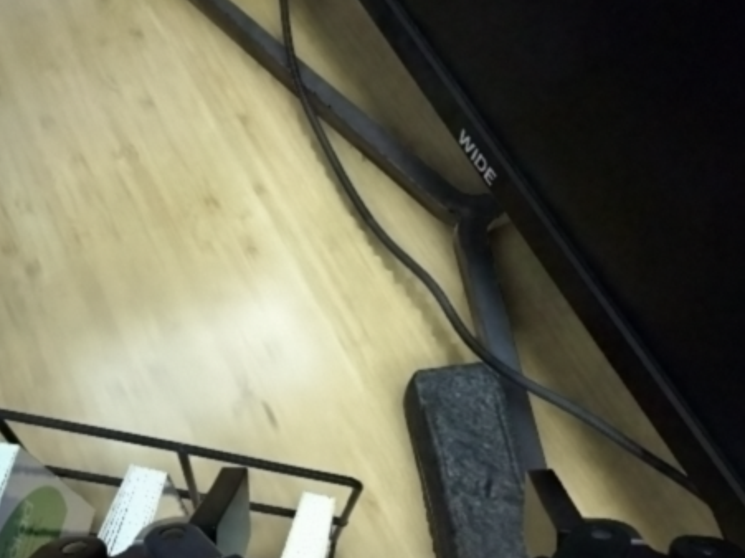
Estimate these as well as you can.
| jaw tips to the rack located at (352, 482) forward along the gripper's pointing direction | 1.9 inches. |
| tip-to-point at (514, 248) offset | 3.3 inches right; 2.1 inches up; 10.3 inches forward. |
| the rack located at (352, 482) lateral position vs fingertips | 0.5 inches left. |
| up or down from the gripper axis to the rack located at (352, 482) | Down. |
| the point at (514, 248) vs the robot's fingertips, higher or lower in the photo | Higher. |
